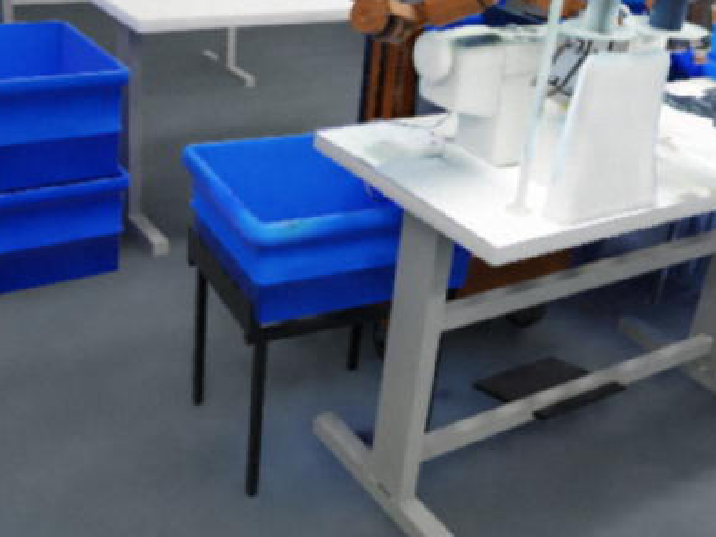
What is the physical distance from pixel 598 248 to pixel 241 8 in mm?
1280

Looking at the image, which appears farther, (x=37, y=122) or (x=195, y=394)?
(x=37, y=122)

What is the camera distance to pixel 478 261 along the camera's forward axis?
225.1 cm

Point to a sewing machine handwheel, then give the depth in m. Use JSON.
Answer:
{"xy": [438, 60], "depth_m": 1.562}

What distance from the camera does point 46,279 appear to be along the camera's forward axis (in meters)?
2.528

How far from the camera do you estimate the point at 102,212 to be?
2520mm

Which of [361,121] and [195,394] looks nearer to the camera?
[195,394]

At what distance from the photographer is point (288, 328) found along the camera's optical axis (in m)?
1.744

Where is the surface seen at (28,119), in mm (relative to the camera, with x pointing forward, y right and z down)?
(2283, -828, -374)

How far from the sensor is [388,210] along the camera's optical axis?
5.545ft

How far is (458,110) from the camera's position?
5.221ft

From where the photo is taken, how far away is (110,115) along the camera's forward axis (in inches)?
94.65

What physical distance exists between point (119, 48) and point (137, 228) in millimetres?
547

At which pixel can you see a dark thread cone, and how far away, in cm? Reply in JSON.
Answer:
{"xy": [675, 11], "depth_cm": 138.9}

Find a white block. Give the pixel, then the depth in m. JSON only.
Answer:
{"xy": [622, 144], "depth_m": 1.449}

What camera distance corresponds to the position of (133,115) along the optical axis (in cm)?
273.2

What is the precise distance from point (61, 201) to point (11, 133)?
23.3 centimetres

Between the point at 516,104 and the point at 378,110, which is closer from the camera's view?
the point at 516,104

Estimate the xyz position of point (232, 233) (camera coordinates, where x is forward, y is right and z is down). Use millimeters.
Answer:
(1728, -235, -65)
